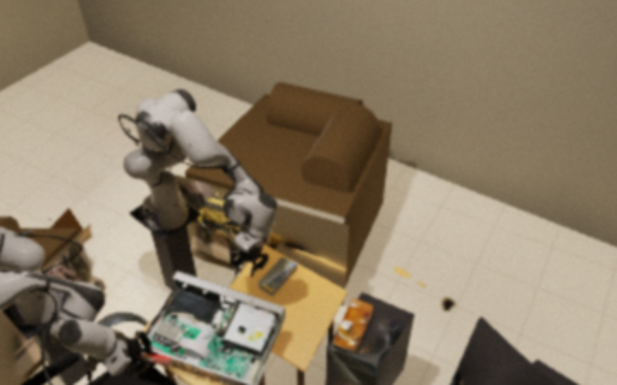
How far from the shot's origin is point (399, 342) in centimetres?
223.1

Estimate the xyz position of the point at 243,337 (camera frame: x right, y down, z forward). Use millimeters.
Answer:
(-223, 496, 2009)

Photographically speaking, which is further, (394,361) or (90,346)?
(394,361)

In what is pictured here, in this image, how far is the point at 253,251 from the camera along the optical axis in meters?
2.02

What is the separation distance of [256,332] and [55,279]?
27.93 inches

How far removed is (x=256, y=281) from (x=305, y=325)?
28.5 centimetres

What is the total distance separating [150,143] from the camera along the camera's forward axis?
2076 millimetres

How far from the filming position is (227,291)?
2125 millimetres

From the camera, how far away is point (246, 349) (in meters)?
2.00

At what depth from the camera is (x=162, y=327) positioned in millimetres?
2047

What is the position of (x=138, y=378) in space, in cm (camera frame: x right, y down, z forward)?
(-60.5, 66.4, 208.2)

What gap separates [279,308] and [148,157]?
0.73 m

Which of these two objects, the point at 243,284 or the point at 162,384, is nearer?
the point at 162,384

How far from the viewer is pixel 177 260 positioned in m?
2.61

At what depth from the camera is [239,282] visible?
2.35 m

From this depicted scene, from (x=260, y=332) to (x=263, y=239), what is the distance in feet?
1.06
